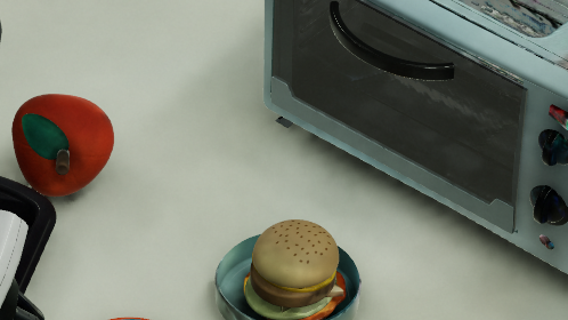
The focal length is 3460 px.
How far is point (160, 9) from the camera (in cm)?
295.5
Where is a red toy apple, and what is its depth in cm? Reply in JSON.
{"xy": [58, 133], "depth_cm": 273.8}
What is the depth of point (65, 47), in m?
2.920
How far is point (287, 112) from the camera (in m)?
2.798
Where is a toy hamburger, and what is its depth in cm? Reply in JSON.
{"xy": [303, 273], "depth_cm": 262.8}
